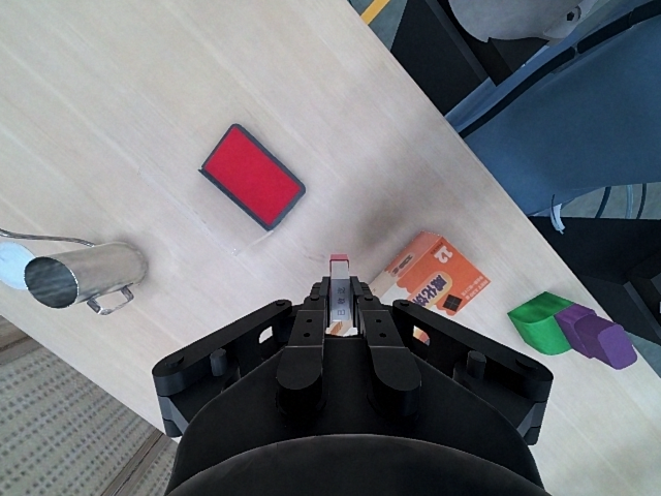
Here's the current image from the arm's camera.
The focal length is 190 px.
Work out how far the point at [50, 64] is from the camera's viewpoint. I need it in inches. 9.8in.
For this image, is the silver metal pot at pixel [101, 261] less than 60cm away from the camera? yep
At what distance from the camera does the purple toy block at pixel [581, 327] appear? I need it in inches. That's 9.0in.
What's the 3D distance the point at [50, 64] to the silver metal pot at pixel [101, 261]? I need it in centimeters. The distance is about 26.5cm.
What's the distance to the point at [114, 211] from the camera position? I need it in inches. Depth: 11.2in.
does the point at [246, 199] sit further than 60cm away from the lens nope
